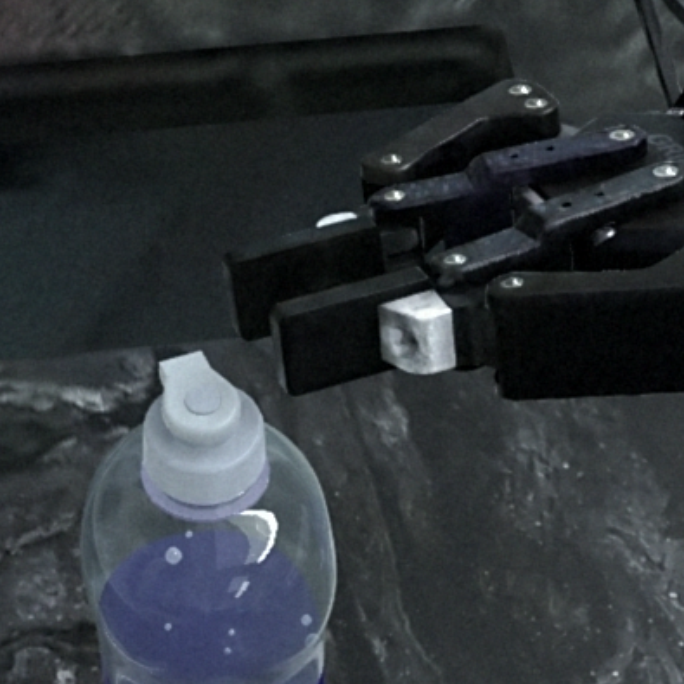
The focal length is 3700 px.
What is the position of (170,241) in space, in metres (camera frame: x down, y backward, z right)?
(-0.043, -1.597, -0.074)

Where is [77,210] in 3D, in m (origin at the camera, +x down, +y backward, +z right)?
(-0.056, -1.576, -0.113)

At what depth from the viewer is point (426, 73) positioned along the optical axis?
1388mm

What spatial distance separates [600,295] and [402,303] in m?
0.048

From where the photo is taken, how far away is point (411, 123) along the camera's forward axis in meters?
1.566

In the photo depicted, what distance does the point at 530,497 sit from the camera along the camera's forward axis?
48.17 inches

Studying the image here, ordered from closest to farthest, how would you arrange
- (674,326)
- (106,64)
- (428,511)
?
(674,326) < (428,511) < (106,64)

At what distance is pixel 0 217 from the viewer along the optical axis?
1573 mm

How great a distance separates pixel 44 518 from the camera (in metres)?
1.216

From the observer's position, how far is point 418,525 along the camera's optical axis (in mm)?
1216

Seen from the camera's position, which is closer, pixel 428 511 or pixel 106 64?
pixel 428 511

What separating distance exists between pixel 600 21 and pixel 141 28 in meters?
0.170

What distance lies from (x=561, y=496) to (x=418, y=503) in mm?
48

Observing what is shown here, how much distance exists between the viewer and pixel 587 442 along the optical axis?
1.240 meters

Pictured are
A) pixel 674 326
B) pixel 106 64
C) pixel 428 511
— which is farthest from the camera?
pixel 106 64

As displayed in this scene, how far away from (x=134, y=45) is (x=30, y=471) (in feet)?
0.669

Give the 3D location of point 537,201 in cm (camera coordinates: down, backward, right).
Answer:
(-3.3, -88.4, 4.7)

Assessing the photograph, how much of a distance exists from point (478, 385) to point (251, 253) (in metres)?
0.388

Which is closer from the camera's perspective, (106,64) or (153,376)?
(153,376)

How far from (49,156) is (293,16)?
8.28 inches

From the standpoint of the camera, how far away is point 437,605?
47.01 inches

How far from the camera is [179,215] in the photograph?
158.6 centimetres
